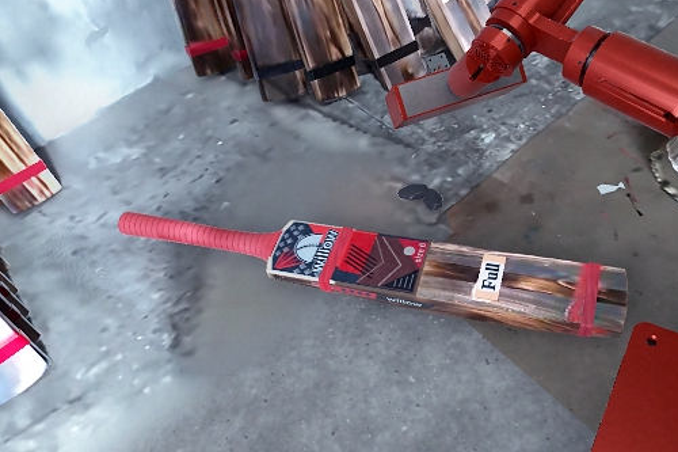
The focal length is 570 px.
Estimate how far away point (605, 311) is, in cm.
80.9
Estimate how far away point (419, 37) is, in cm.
127.6
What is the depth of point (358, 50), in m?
1.297
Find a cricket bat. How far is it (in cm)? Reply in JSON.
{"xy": [419, 266], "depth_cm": 89.1}
